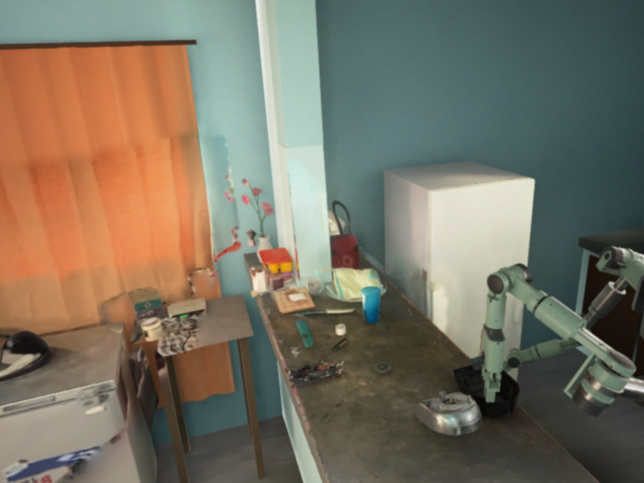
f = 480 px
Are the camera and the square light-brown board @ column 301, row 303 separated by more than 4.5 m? no
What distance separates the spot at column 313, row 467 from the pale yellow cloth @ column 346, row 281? 0.86 m
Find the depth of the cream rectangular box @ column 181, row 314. 2.45 m
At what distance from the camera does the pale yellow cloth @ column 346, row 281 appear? 2.09 m
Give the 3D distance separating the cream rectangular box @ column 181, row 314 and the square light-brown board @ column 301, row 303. 0.74 m
